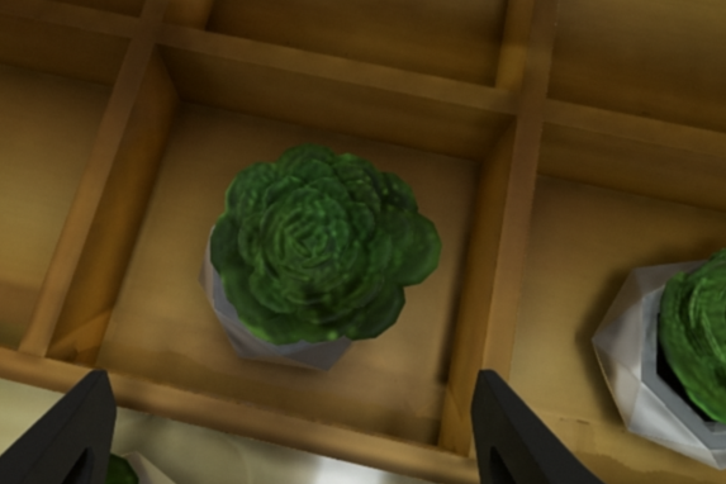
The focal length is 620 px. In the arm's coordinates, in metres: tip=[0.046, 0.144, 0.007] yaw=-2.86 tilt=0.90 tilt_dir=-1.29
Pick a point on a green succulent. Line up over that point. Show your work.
Green succulent: at (331, 242)
Going straight down, the gripper lands at: (300, 392)
Error right in the image: about 0.010 m
Error up in the image: about 0.042 m
Image right, in the arm's axes = (cos(yaw), sin(yaw)) = (cos(-2.86), sin(-2.86)) = (-0.961, -0.278)
Image up, in the arm's axes = (-sin(yaw), cos(yaw)) = (0.278, -0.961)
Move = error right * image right + error up * image up = 0.010 * (-0.961, -0.278) + 0.042 * (0.278, -0.961) = (0.002, -0.043) m
New position = tip + move = (0.046, 0.144) + (0.002, -0.043) = (0.048, 0.101) m
Length of the move = sqrt(0.002^2 + (-0.043)^2) = 0.043 m
Lined up to begin with (within 0.02 m)? 0.043 >= 0.02, so no
